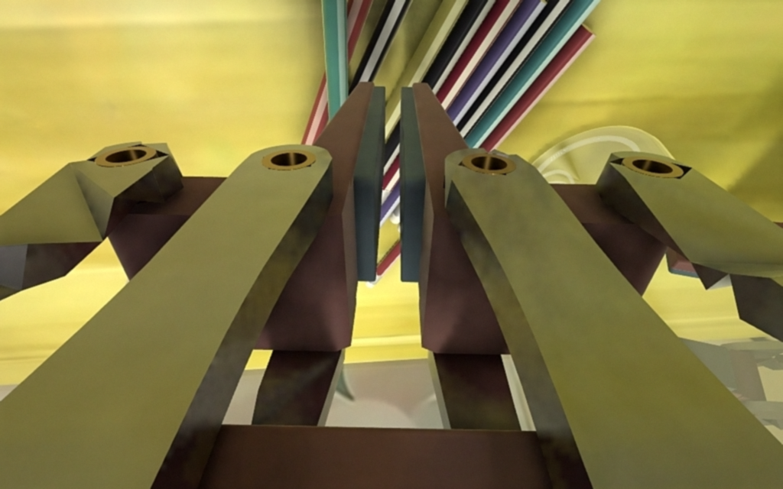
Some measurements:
In order to align with the red striped pencil located at column 486, row 28, should the arm translate left or right? Tell me briefly.

I'm going with right.

Check whether the end effector's approach axis comes within 0.041 m of the spot at pixel column 446, row 84. (Y/N)

Y

What is the current distance between the fingertips and the black pencil located at column 473, row 15 in metres? Tell me briefly.

Close to 0.050 m.

Which of these is nearer to the robot's fingertips: the spot at pixel column 708, row 62 or the spot at pixel column 298, row 117? Tell me briefly.

The spot at pixel column 298, row 117 — that one's closer.

what's the forward distance to the red striped pencil located at column 486, row 28 from the fingertips along the approach axis
Give it in metres. Tell me briefly.

I'd say 0.038 m.

